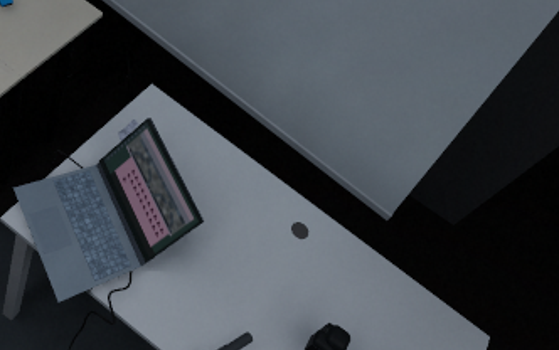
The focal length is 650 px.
Distance of the surface at 325,307 from the lens? 6.1 ft
From the camera's point of view, how much farther is the surface at 253,10 than the laptop at 91,217? 0.9 ft
How far does the surface at 229,147 lie from the point of view of this shot? 6.6 ft
Is the surface at 433,315 nearer than 10 ft to the camera or not? Answer yes or no. yes
Estimate, in the real 3D scene, the distance from the laptop at 91,217 to the surface at 253,10. 2.6 ft
Let me check the distance from the surface at 346,138 to the surface at 229,147. 1.2 ft
